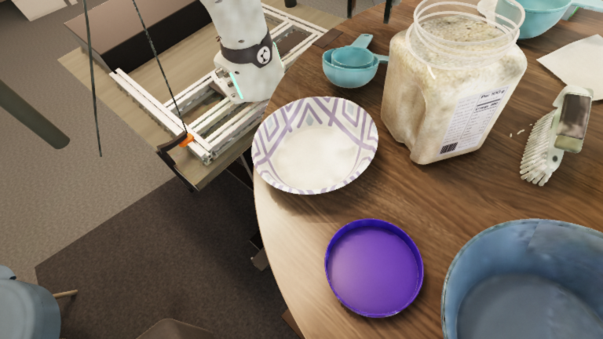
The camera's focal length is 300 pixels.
Camera-to-white brush seen at (541, 143) range (mm)? Answer: 328
Is the blue ladle seen at (344, 77) set back farther from the camera than the point at (537, 234)? Reply YES or NO. Answer: YES
Depth reading at the jar seen at (399, 122) (mm)? Answer: 352
Estimate the distance from the camera to the patterned paper plate seen at (312, 129). Measure in mm. Answer: 410
the depth at the point at (140, 289) (mm)? Answer: 1421
